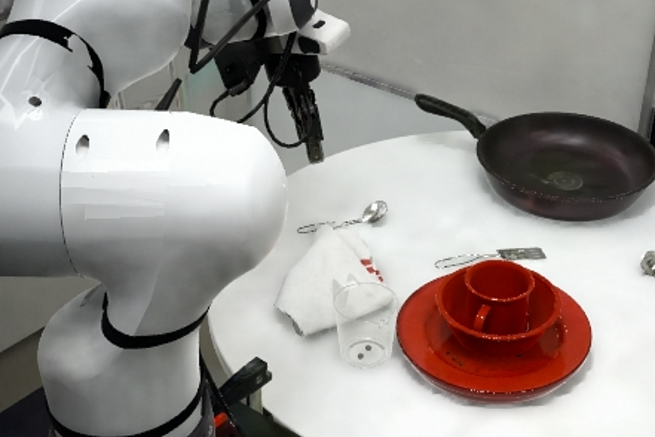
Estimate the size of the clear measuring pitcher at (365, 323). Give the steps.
Real span ≈ 11.2 cm
Opposite edges: (365, 282), (365, 368)
Span in the image = 368 − 282 = 86 px
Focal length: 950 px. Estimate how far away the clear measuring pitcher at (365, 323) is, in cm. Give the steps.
Depth = focal length × real span ÷ span in the image = 950 × 11.2 ÷ 86 = 123.7 cm
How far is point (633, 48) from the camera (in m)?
1.906
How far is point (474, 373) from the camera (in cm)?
121.9
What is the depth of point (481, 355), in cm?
124.8
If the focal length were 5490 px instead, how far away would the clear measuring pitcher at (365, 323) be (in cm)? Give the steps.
Depth = focal length × real span ÷ span in the image = 5490 × 11.2 ÷ 86 = 715.0 cm
